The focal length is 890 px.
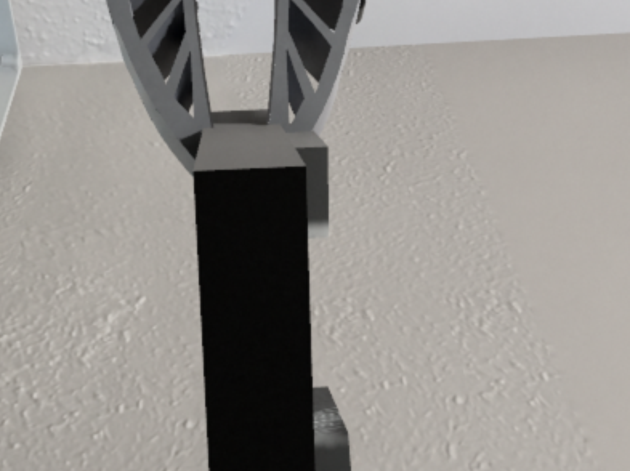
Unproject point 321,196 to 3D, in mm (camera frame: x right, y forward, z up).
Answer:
(1, 188, 8)

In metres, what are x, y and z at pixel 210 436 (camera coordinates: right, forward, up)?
(-0.018, 0.151, -0.034)

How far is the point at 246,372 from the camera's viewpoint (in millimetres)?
150

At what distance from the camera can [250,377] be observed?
150 mm

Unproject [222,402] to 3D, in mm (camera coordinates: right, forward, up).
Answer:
(-16, 150, -28)

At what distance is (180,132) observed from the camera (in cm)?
20.9

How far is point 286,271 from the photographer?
0.147 meters

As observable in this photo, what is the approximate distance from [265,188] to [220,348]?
28 millimetres

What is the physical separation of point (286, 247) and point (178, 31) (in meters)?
0.100

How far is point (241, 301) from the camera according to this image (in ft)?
0.484

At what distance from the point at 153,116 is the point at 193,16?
0.087ft

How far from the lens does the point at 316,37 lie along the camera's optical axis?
0.219 metres

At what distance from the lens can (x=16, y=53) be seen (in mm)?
679

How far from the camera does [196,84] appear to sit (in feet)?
0.692

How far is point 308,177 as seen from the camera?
186 mm

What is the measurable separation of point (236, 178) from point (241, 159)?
1.1 cm

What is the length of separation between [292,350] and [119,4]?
4.28 inches
